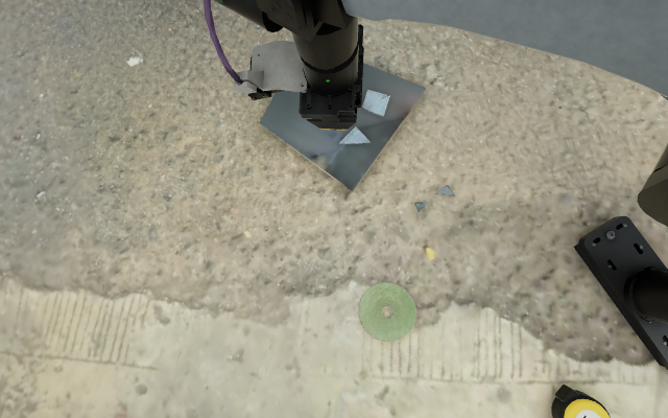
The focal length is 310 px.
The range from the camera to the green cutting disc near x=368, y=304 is 17.2 inches.
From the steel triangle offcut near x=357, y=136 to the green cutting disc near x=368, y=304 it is 9.4 inches.
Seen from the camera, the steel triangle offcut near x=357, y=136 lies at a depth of 17.4 inches.
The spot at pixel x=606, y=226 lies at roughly 16.0 inches from the camera.
